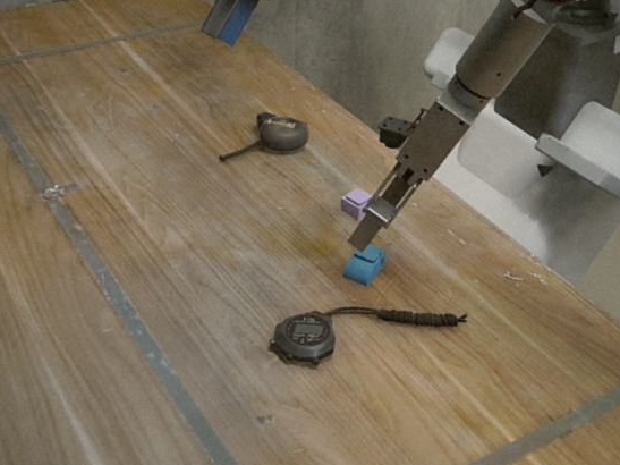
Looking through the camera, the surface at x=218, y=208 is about forty-one inches away.
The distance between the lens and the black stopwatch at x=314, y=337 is thirty-three inches.
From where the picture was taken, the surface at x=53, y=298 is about thirty-five inches away.
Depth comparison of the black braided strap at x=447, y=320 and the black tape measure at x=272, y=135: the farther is the black tape measure.
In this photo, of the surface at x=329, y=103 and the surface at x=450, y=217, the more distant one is the surface at x=329, y=103.
